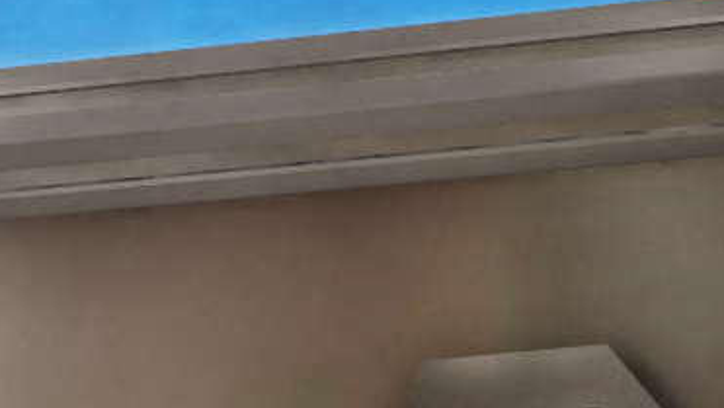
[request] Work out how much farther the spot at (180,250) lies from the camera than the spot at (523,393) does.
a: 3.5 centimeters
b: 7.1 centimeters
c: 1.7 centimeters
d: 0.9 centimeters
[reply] a
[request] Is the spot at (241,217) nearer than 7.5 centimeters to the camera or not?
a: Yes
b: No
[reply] b
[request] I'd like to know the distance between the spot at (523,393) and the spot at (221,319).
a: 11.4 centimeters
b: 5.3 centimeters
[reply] b
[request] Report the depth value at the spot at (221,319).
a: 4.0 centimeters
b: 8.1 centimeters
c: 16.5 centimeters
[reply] c
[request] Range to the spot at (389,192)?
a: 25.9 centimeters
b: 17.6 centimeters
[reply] b
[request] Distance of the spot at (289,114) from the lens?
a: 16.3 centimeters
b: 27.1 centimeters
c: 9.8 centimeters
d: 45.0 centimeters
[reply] a
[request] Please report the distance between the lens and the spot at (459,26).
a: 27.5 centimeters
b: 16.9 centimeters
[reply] b
